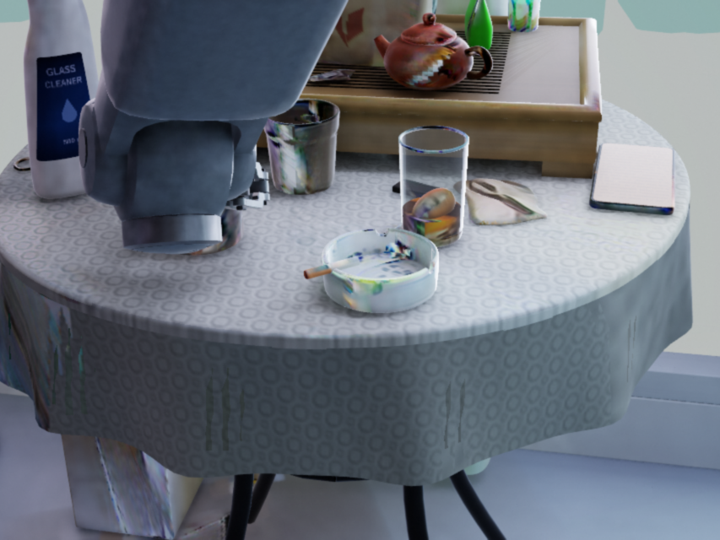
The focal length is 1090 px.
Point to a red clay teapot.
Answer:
[408, 56]

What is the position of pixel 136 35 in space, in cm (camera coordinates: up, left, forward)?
(10.6, 10.1, 48.8)

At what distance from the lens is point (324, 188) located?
101.4 cm

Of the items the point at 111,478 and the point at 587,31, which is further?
the point at 111,478

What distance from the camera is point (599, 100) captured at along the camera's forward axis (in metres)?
1.027

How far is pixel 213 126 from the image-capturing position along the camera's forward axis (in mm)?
598

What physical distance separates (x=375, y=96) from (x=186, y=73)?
22.28 inches

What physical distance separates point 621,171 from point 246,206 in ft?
1.281

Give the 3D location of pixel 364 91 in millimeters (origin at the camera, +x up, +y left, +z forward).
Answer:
(177, -4, 1075)

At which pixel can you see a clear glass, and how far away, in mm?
[433, 148], 924 mm

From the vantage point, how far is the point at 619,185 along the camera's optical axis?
3.281 ft

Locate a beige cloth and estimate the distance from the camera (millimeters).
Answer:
[489,198], 972 millimeters

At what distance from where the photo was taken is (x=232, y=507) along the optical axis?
119.4 centimetres

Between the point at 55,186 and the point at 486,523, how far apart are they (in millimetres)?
769

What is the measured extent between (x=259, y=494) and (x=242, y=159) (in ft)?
3.143

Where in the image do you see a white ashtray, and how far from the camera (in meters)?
(404, 259), 0.875 meters

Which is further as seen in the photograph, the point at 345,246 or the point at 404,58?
the point at 404,58

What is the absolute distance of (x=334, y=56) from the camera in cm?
115.0

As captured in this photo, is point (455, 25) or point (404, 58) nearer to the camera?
point (404, 58)

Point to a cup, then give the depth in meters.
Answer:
(301,136), 0.974 meters

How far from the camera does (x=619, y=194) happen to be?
98.2cm

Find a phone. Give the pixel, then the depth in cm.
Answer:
(650, 175), 101.8 cm

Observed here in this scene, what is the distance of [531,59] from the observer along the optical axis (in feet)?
3.803
